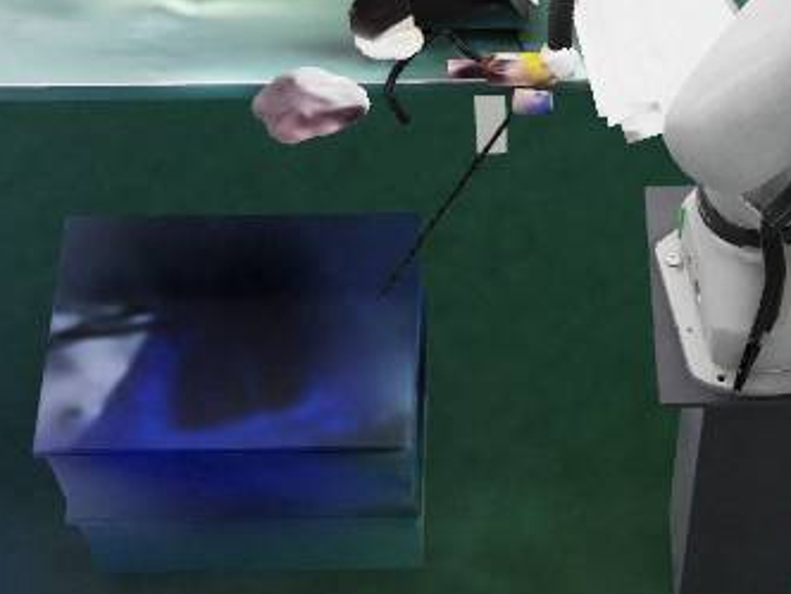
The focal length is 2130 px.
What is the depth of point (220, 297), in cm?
246.2
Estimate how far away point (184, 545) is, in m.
2.593
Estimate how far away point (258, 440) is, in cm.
236.0
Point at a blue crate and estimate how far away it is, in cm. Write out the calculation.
Position in the image: (175, 370)
Edges: (41, 394), (428, 390)
Size in the image = sqrt((428 - 41)^2 + (394 - 390)^2) = 387 px
Real size: about 47.0 cm
Depth = focal length * real size / size in the image = 2130 * 47.0 / 387 = 258.7 cm
